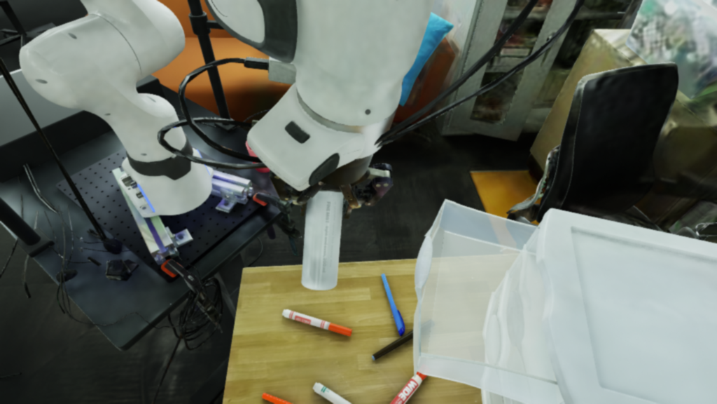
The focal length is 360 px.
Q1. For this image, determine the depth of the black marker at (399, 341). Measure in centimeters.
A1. roughly 66.7cm

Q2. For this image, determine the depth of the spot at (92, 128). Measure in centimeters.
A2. roughly 101.7cm

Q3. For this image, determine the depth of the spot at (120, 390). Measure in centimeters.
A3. roughly 127.8cm

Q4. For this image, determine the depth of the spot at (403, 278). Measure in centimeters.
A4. roughly 77.4cm

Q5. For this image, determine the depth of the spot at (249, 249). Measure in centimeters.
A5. roughly 170.9cm

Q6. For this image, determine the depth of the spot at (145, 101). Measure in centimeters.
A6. roughly 63.3cm

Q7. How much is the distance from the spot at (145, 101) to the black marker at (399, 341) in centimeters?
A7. roughly 63.5cm

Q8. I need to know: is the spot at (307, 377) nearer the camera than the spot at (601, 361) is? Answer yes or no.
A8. no

